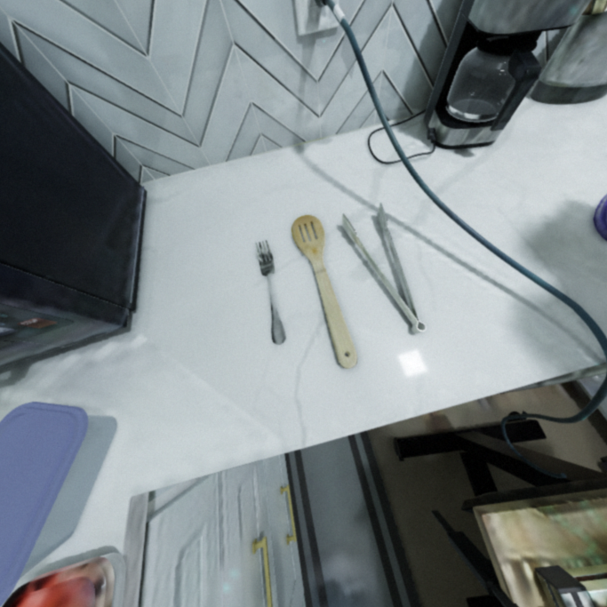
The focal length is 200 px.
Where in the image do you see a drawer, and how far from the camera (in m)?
(286, 560), 0.734 m

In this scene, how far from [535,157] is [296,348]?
2.097 ft

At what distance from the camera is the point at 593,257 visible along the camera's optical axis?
28.2cm

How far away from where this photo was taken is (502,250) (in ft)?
1.02

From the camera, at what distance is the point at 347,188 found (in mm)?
412

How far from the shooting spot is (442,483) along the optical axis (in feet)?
3.02

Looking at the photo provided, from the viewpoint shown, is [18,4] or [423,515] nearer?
[18,4]

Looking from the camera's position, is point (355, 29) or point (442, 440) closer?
point (355, 29)

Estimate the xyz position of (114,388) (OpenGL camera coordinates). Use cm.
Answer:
(-28.5, -12.4, -33.7)

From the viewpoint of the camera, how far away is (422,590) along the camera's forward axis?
2.744ft

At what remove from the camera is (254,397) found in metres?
0.30

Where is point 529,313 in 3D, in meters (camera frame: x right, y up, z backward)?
(0.338, -0.011, -0.272)

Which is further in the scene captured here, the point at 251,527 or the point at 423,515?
the point at 423,515

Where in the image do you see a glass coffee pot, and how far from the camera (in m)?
(510,62), 0.277 m

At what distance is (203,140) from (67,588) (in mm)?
701

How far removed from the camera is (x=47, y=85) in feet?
1.14

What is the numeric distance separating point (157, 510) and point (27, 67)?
29.26 inches

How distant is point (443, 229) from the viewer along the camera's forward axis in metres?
0.34

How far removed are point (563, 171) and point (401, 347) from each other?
20.10 inches
